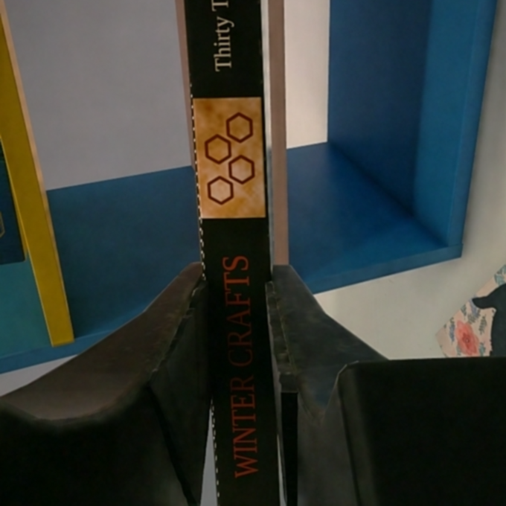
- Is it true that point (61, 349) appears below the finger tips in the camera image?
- yes
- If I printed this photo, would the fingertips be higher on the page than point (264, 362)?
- yes
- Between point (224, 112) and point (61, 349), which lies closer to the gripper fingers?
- point (224, 112)
